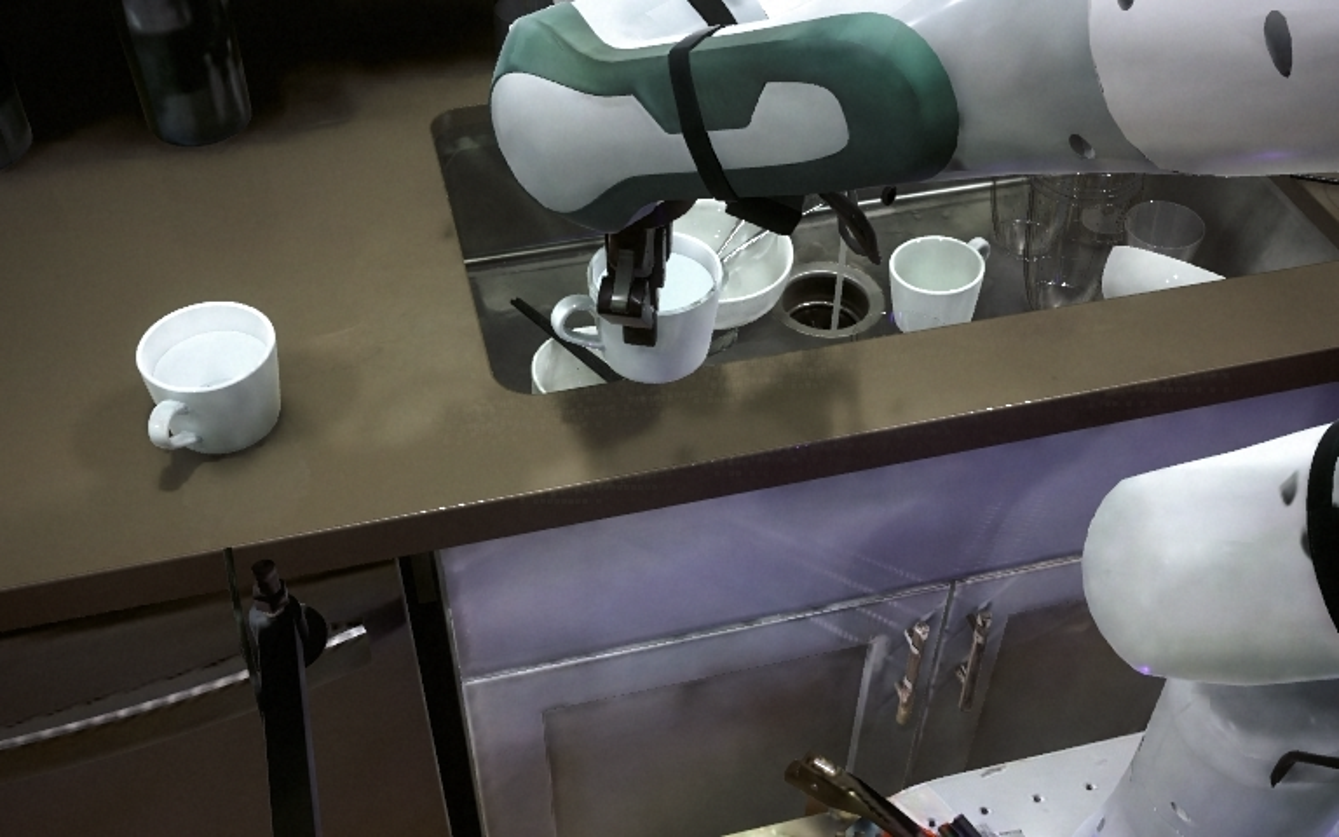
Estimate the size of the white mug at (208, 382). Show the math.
Actual span ≈ 10.6 cm
Endpoints: (201, 303), (216, 453)
Apparent span = √((216 - 201)² + (453 - 303)²) = 151 px
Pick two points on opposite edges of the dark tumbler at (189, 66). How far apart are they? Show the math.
Actual span ≈ 9.1 cm
Endpoints: (132, 78), (240, 56)
Apparent span = √((240 - 132)² + (78 - 56)²) = 110 px
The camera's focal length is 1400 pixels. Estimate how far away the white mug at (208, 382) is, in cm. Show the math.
Distance from the camera = focal length × actual span / apparent span = 1400 × 10.6 / 151 = 98.3 cm
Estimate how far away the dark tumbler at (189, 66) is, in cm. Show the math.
Distance from the camera = focal length × actual span / apparent span = 1400 × 9.1 / 110 = 115.8 cm
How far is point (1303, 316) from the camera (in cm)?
109.1
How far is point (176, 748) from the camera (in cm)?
106.4
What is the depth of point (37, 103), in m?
1.283
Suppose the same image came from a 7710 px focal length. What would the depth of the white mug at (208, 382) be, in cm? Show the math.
Distance from the camera = focal length × actual span / apparent span = 7710 × 10.6 / 151 = 541.2 cm
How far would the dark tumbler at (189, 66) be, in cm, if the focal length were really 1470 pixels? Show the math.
Distance from the camera = focal length × actual span / apparent span = 1470 × 9.1 / 110 = 121.6 cm
